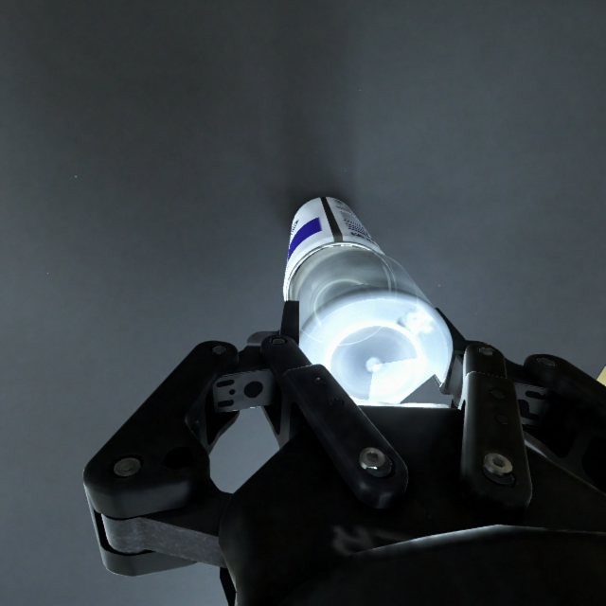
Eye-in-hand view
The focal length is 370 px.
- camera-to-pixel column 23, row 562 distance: 53.1 cm
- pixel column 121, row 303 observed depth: 37.4 cm
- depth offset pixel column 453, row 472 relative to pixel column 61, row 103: -22.6 cm
